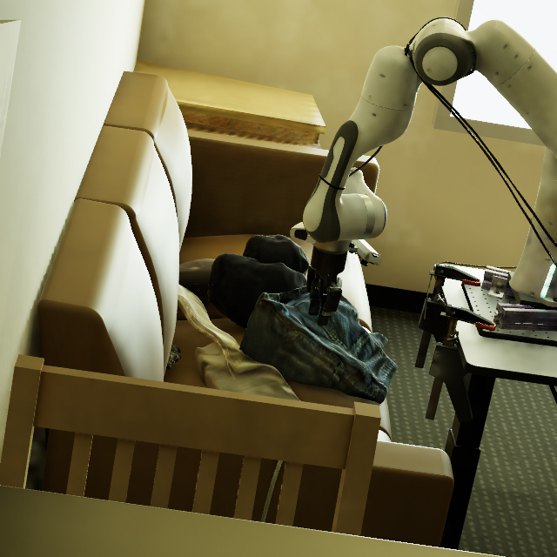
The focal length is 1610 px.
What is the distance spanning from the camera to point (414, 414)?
455.5cm

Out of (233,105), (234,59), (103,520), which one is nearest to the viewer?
(103,520)

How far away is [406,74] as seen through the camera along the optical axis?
3192mm

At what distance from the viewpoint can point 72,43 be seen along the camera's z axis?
2.688 metres

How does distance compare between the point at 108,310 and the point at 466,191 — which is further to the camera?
the point at 466,191

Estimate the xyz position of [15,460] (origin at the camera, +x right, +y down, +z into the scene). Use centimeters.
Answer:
(-32.7, 22.6, 200.0)

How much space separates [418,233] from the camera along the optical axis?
523.6cm

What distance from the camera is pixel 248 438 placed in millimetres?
2022

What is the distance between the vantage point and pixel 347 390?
3516 mm

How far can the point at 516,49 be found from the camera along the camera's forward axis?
10.317 feet

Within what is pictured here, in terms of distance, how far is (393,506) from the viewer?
272.5 centimetres

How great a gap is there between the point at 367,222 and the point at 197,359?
20.52 inches

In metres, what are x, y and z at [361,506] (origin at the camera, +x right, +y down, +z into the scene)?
(0.105, 0.288, 2.030)

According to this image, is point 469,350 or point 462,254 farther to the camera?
point 462,254

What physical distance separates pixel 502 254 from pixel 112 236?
2.424 meters

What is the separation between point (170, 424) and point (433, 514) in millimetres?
849

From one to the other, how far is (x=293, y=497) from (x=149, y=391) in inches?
8.97
